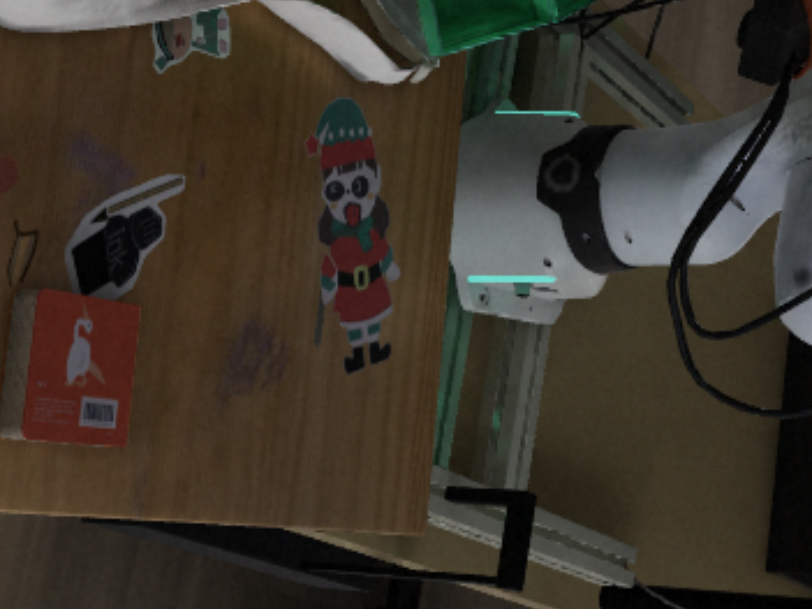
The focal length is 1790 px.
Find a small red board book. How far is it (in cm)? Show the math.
Location: (63, 371)
Edges: (60, 444), (75, 294)
Span in the image = sqrt((75 - 60)**2 + (444 - 294)**2) = 151 px
Actual span ~ 6.9 cm
Distance from the camera = focal length * actual span / span in the image = 1790 * 6.9 / 151 = 81.8 cm
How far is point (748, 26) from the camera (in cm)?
92.8
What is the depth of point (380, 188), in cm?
109.0
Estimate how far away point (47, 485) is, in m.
0.840
